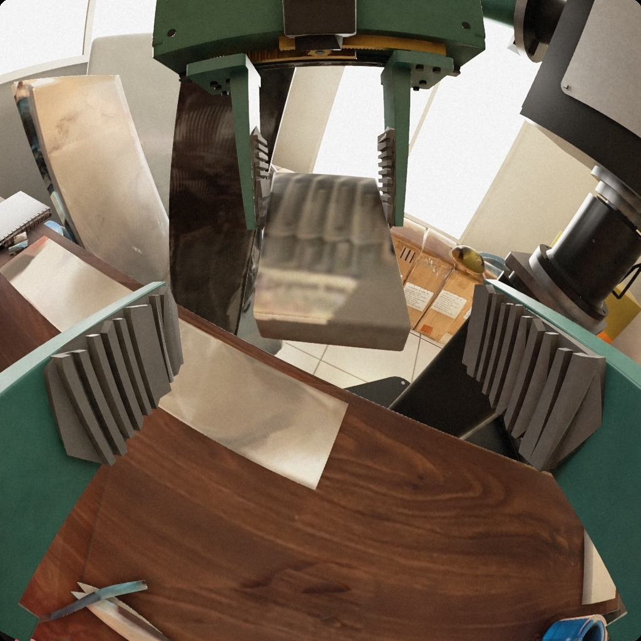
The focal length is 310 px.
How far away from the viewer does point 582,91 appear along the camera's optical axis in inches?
7.13

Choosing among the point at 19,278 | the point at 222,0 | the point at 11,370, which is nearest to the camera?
the point at 11,370

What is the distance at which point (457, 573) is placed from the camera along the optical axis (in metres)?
0.210

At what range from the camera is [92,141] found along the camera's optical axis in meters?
0.470

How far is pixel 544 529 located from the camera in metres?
0.251

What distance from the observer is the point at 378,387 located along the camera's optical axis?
0.927 m

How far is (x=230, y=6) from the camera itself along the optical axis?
0.079 meters

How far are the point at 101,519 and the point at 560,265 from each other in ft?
1.764

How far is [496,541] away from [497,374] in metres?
0.327

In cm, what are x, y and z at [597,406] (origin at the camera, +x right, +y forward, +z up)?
(4.1, 3.2, -1.3)

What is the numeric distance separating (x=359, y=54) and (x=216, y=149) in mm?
248

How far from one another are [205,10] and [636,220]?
1.345 feet

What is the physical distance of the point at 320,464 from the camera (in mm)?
264

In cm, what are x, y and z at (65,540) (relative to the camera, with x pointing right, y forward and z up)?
(-20.9, 14.5, -18.1)

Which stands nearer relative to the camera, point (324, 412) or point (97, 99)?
point (324, 412)

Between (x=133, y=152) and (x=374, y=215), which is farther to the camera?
(x=133, y=152)

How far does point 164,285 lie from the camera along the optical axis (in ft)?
0.246
